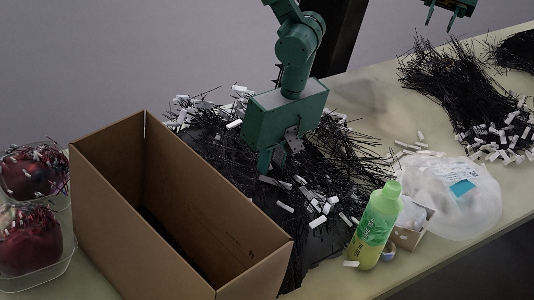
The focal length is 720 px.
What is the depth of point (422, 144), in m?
1.763
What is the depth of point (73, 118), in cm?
271.8
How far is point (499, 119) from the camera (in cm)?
184.0
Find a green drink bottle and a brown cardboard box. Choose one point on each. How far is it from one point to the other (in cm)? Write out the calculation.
Green drink bottle: at (376, 227), depth ≈ 133.0 cm
Brown cardboard box: at (234, 261), depth ≈ 122.5 cm
Difference in the image plane ≈ 26.4 cm
Depth difference = 133.0 − 122.5 = 10.5 cm
Distance = √(difference in the image plane² + depth difference²) = √(26.4² + 10.5²) = 28.4 cm
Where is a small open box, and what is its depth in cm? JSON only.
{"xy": [415, 238], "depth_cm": 145.5}
